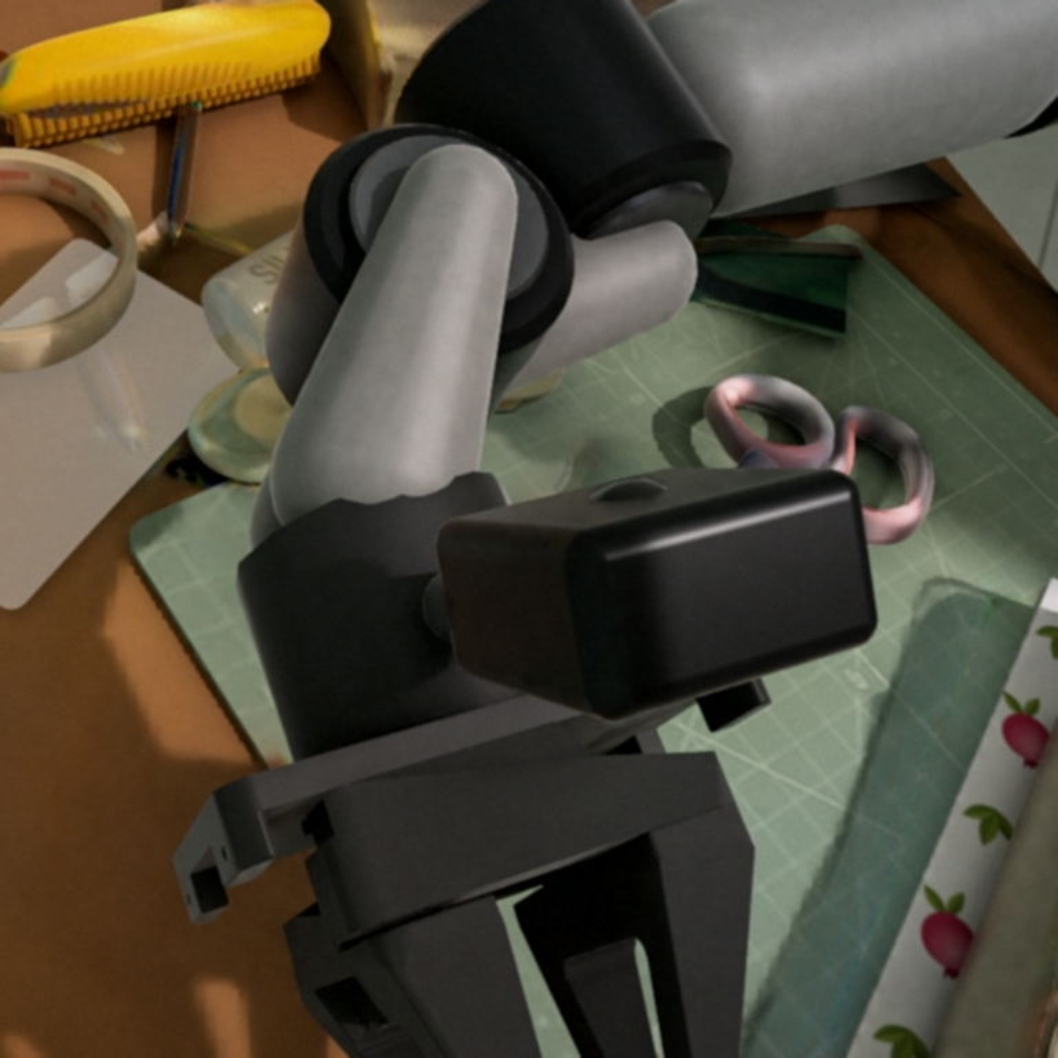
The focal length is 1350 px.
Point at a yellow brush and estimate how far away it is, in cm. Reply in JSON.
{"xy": [179, 42], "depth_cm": 45.9}
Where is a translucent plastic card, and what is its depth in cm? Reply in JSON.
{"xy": [37, 452], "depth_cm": 39.5}
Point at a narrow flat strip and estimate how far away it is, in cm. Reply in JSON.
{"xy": [794, 247], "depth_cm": 48.8}
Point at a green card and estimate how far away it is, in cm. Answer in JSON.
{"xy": [763, 285], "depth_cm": 47.7}
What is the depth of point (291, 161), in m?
0.487
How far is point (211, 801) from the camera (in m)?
0.215
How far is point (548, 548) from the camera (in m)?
0.157
